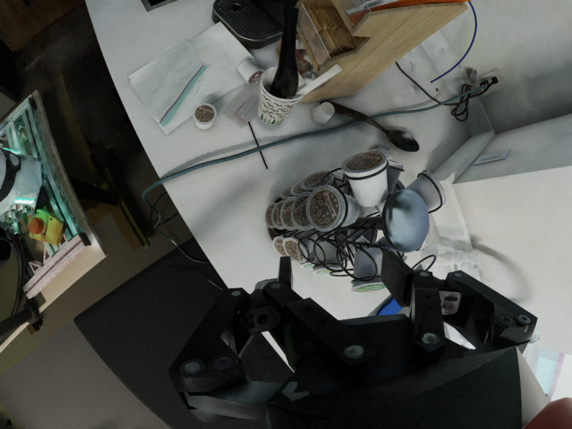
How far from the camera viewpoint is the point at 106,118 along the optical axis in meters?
1.16

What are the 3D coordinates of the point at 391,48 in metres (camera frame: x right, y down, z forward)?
(0.200, -0.315, 0.379)

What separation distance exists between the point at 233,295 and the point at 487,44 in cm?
102.9

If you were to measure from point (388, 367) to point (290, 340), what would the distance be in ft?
0.14

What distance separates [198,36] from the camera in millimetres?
494

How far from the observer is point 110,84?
1163mm

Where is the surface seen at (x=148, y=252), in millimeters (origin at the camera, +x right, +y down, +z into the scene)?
(-750, 208, 1230)

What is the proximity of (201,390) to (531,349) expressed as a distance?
1.94 metres

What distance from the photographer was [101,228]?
1.15 meters

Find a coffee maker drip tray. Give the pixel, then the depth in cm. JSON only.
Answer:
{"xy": [261, 25], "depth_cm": 51.0}

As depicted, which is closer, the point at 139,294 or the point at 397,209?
the point at 397,209

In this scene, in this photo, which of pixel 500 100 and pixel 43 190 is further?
pixel 500 100

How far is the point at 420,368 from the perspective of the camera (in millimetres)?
61

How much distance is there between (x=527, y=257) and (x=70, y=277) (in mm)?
1212

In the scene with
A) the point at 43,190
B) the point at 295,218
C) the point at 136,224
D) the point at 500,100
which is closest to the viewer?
the point at 295,218

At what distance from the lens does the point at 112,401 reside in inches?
42.21

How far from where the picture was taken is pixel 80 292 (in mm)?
1085

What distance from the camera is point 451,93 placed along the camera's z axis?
0.77m

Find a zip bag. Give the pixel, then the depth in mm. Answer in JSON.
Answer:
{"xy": [146, 90], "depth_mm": 460}

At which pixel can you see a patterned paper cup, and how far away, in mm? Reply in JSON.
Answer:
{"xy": [270, 110], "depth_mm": 468}
